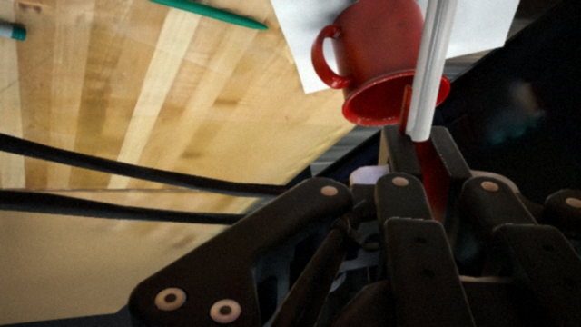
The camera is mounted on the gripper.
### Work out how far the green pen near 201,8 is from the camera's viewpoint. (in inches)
approx. 14.4 inches

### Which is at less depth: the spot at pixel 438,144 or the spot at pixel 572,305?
the spot at pixel 572,305

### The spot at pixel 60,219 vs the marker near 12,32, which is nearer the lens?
the marker near 12,32

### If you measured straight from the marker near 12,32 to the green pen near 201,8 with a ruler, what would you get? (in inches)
approx. 5.5 inches

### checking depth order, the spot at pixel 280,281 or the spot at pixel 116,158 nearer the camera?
the spot at pixel 280,281

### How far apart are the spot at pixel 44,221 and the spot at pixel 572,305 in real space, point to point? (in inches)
approx. 33.3 inches

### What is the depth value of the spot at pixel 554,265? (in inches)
approx. 3.3 inches

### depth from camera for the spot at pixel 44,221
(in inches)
approx. 31.1 inches

